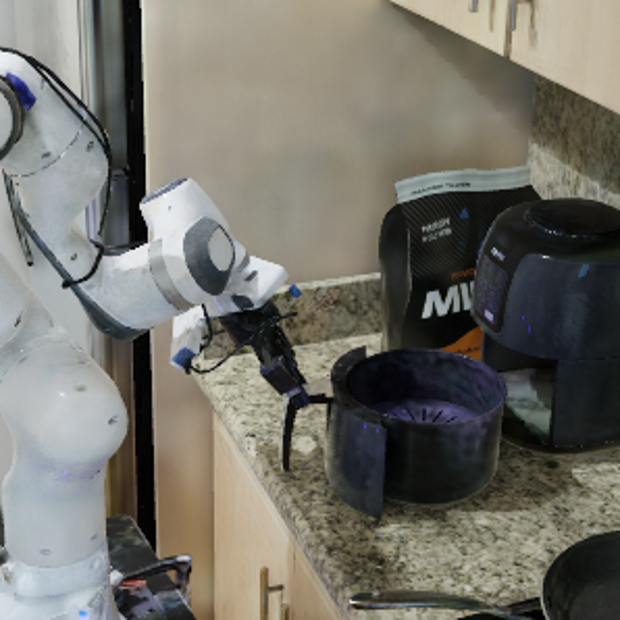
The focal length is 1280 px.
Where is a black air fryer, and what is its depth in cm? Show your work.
Location: (566, 254)
Edges: (570, 198), (570, 455)
Apparent size = 455 - 198 = 257 px
Real size ≈ 37.7 cm
Depth = focal length * real size / apparent size = 1280 * 37.7 / 257 = 187.8 cm
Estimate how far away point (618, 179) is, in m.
2.007
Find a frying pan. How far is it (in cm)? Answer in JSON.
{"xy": [612, 602], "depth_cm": 145.9}
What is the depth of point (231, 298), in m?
1.619
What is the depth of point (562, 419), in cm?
182.6
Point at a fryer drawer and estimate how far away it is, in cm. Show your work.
Location: (381, 423)
Edges: (325, 443), (503, 403)
Apparent size = sqrt((503 - 325)^2 + (443 - 403)^2) = 182 px
Real size ≈ 25.9 cm
Depth = focal length * real size / apparent size = 1280 * 25.9 / 182 = 182.2 cm
